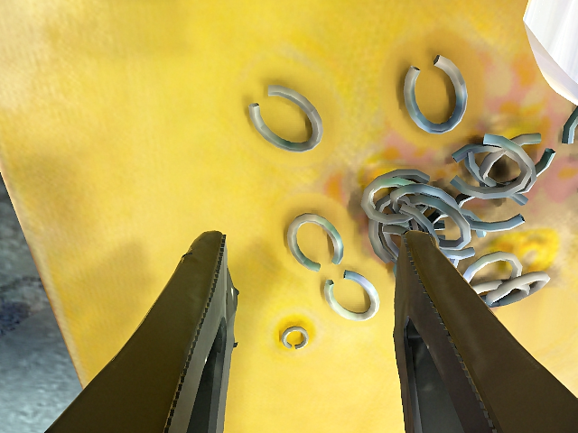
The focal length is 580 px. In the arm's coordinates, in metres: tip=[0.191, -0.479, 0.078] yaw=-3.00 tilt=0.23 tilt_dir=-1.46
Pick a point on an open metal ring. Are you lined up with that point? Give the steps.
Open metal ring: at (275, 139)
Where the gripper would land: (304, 145)
Offset right in the image ≈ -0.008 m
Offset up in the image ≈ 0.002 m
Image right, in the arm's axes = (cos(yaw), sin(yaw)) = (cos(-3.00), sin(-3.00)) = (-0.990, -0.141)
Image up, in the arm's axes = (-sin(yaw), cos(yaw)) = (0.141, -0.990)
Move = offset right × image right + offset up × image up = -0.008 × (-0.990, -0.141) + 0.002 × (0.141, -0.990) = (0.008, -0.001) m
Goal = tip + move = (0.191, -0.479) + (0.008, -0.001) = (0.199, -0.480) m
Length of the move = √(0.008² + (-0.001)²) = 0.008 m
Lined up (within 0.02 m)? 0.008 < 0.02, so yes
